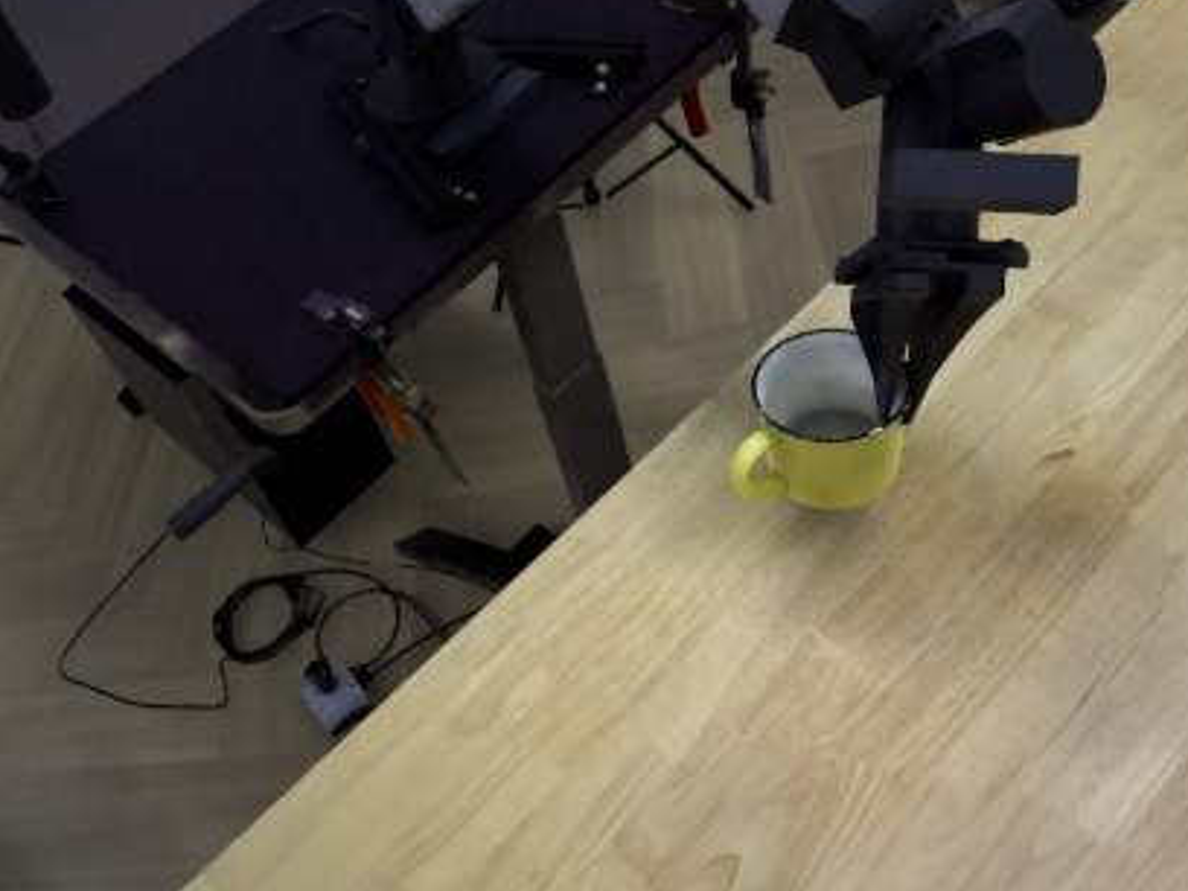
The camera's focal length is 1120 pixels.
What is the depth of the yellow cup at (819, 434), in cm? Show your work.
Real span: about 11.7 cm
Opposite edges: (807, 503), (839, 329)
Span in pixels = sqrt((839 - 807)^2 + (503 - 329)^2) = 177 px
Depth = focal length * real span / span in pixels = 1120 * 11.7 / 177 = 74.0 cm
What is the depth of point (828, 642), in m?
0.734
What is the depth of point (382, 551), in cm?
179.1
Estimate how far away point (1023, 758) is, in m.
0.652
